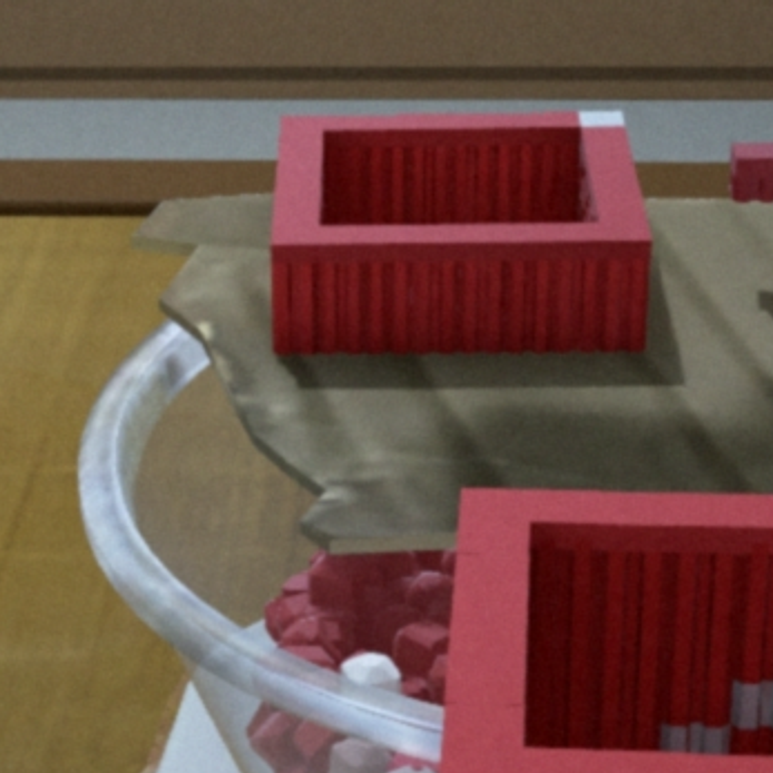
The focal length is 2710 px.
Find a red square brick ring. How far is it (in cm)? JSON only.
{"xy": [535, 190], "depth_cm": 44.2}
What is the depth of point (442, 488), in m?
0.366
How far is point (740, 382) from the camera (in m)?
0.392
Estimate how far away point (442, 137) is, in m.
0.438
